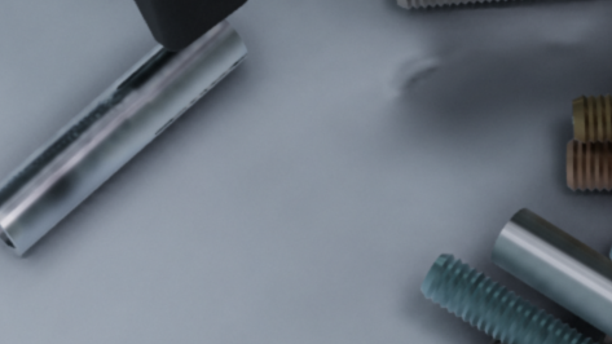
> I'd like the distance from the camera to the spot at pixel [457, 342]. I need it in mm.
The photo places the spot at pixel [457, 342] at a depth of 356 millimetres.
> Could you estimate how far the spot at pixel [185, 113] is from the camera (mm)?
The camera is separated from the spot at pixel [185, 113] by 380 millimetres.
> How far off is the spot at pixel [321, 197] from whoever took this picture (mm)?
In this image, the depth of the spot at pixel [321, 197] is roughly 370 millimetres.
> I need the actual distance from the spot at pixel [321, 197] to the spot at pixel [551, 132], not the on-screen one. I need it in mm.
A straight line from the spot at pixel [321, 197] to the spot at pixel [551, 132] would be 36 millimetres long.
